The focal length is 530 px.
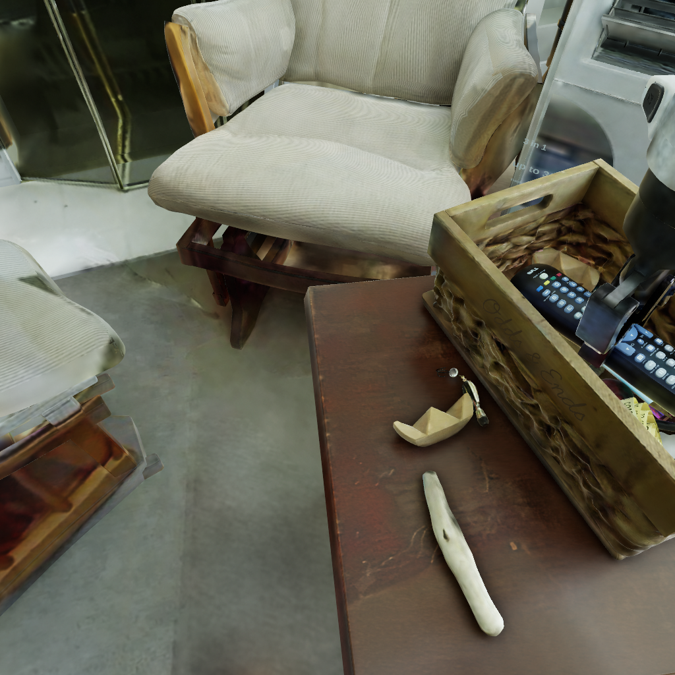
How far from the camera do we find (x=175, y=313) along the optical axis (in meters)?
1.322

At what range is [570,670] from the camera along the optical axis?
0.361 meters

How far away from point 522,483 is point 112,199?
4.961 feet

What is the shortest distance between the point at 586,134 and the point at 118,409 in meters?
1.020

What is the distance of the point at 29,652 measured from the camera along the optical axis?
860 millimetres

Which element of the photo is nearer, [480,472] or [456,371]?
[480,472]

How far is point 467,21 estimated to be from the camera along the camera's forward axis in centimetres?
101.8

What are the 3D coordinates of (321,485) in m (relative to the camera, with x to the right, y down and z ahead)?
(-0.032, 0.291, 1.040)

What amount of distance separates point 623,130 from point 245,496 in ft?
2.866

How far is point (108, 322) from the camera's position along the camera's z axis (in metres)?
1.302

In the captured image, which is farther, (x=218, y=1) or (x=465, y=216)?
(x=218, y=1)

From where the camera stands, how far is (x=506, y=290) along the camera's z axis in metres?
0.414

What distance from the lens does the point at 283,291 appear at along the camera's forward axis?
54.01 inches

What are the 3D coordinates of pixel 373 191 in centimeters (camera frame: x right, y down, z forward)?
(5.5, -22.4, 81.3)

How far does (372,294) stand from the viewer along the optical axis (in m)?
0.576

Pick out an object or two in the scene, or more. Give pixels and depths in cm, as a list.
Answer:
- metal fishing spinner (453, 372): 50.2 cm
- driftwood stick (470, 584): 38.0 cm
- pale carved block (429, 432): 44.7 cm

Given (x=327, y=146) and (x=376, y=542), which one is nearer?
(x=376, y=542)

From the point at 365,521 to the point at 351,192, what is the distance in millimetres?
531
